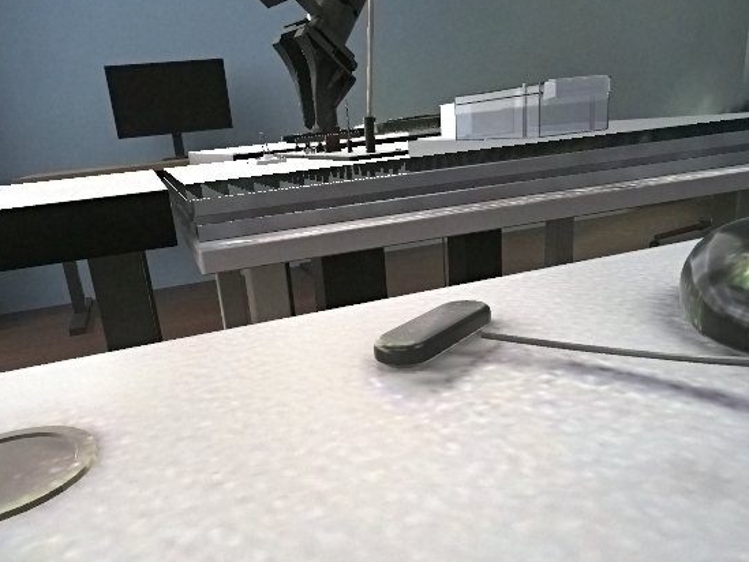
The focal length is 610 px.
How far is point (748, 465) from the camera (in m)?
0.157
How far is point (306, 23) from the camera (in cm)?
77.5
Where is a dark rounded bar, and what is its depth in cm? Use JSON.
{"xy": [412, 347], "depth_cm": 23.6}
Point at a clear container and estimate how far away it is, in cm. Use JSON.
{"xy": [588, 109], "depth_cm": 73.0}
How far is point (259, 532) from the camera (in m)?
0.151
